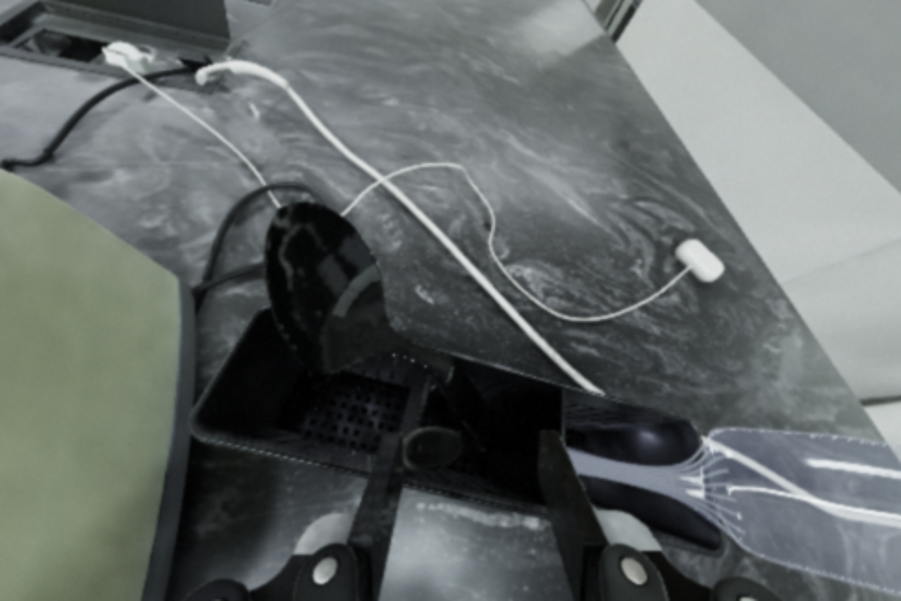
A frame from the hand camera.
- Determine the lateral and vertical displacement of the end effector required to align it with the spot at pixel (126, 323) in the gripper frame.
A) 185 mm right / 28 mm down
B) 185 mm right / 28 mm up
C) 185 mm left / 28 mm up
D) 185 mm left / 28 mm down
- C
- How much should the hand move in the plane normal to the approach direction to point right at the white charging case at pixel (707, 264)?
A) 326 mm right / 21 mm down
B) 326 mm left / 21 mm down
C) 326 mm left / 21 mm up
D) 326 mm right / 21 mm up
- D
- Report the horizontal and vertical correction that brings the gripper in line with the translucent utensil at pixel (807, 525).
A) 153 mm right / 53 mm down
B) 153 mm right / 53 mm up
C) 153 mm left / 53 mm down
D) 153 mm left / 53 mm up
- A
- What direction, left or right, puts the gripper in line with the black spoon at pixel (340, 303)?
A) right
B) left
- B
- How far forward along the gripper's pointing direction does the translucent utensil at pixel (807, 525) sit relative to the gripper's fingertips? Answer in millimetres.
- 15 mm.
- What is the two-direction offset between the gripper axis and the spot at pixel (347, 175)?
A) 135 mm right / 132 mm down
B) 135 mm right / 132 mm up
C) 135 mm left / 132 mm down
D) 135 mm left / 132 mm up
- D
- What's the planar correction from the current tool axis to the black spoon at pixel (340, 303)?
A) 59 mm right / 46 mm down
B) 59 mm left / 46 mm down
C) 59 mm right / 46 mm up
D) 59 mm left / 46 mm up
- D
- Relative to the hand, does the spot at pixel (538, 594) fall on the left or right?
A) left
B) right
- B
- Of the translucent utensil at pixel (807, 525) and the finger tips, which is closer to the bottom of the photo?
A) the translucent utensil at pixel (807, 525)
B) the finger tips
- A
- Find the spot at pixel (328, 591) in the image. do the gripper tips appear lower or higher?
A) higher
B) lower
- A
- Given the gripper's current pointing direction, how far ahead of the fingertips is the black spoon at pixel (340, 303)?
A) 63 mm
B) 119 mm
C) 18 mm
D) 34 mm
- D
